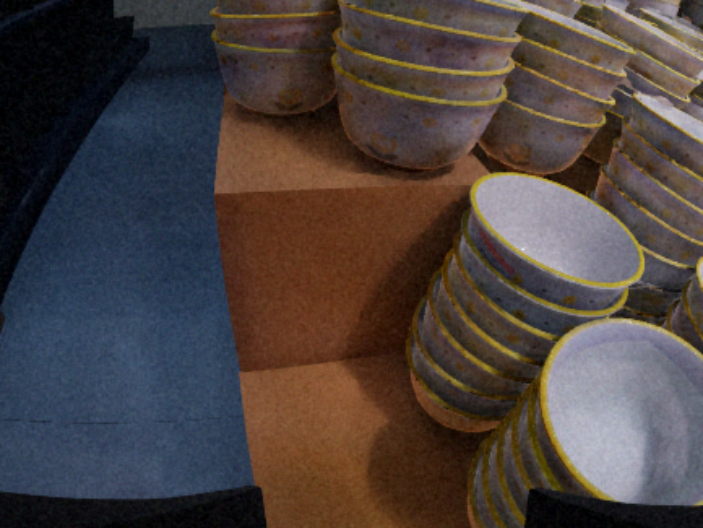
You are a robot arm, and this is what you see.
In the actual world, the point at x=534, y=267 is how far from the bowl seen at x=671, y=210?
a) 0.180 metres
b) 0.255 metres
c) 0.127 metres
c)

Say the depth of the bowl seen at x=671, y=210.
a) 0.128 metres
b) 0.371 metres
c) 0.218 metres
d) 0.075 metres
c)

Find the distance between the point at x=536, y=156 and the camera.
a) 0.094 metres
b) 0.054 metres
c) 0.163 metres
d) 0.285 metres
d)

